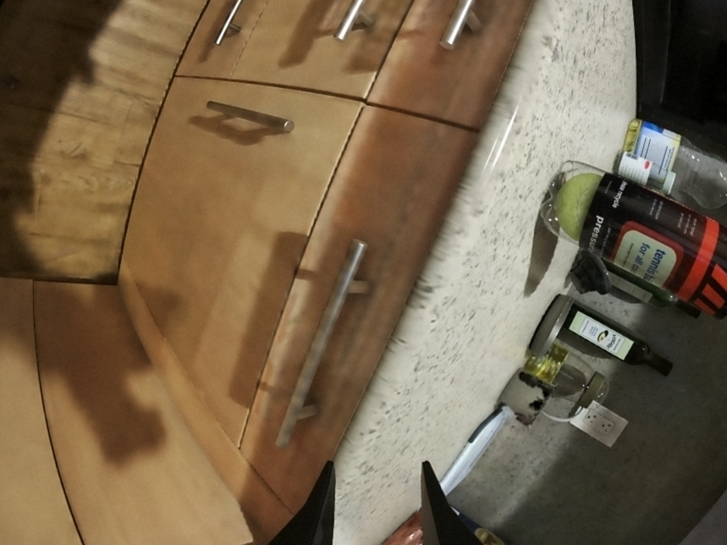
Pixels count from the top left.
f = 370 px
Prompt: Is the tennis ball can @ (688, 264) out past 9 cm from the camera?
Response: Yes.

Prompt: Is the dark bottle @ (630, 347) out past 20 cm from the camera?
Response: Yes.

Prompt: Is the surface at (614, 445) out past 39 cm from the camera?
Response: Yes.

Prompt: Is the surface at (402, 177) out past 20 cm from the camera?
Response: Yes.

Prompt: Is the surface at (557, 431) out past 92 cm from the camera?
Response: No.

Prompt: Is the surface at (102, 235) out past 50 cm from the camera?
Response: Yes.

